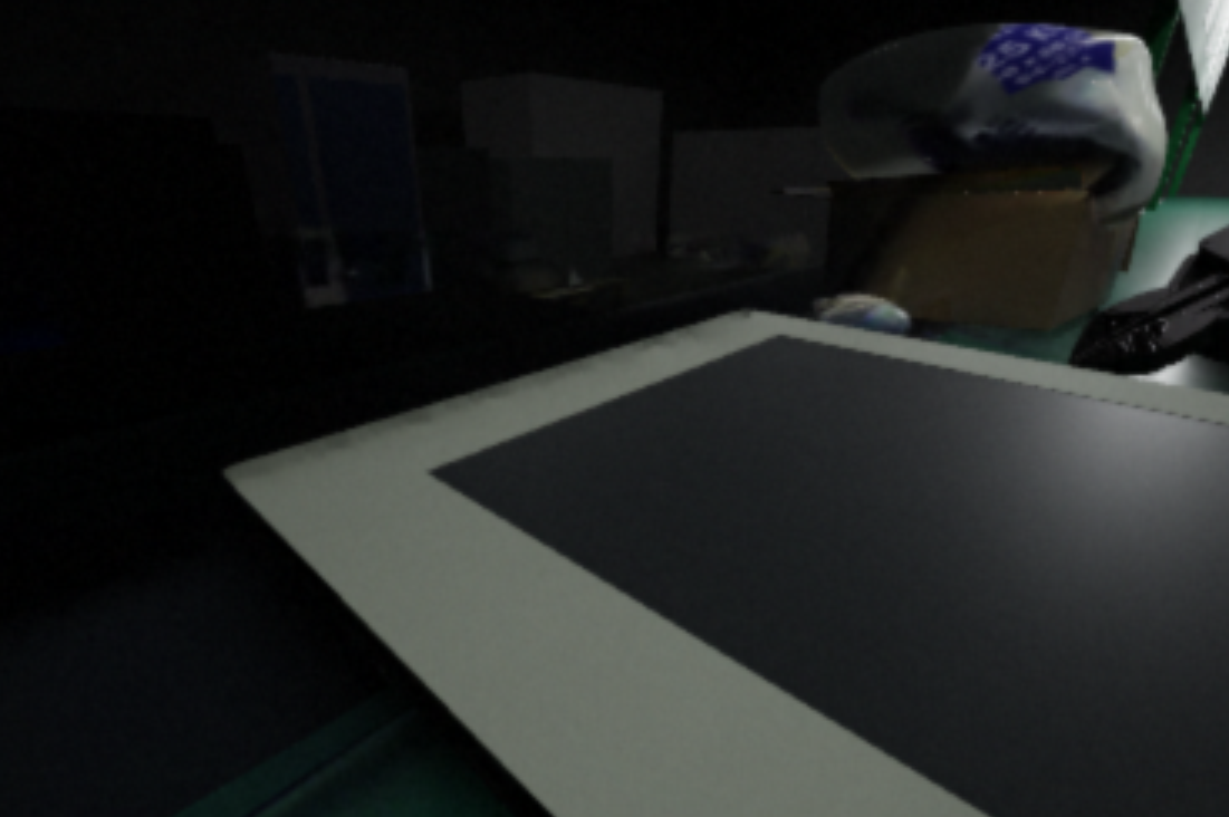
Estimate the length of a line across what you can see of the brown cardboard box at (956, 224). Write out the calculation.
Physical size ≈ 17.9 cm
Edges: (954, 171), (961, 320)
Size in the image = √((961 - 954)² + (320 - 171)²) = 149 px
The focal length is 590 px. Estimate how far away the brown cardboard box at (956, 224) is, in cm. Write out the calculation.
Distance from the camera = focal length · physical size / size in the image = 590 · 17.9 / 149 = 70.9 cm
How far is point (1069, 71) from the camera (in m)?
0.590
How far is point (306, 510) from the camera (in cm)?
27.5
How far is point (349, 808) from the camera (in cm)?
18.2
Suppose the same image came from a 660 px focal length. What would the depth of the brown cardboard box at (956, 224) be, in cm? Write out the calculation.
Distance from the camera = focal length · physical size / size in the image = 660 · 17.9 / 149 = 79.3 cm
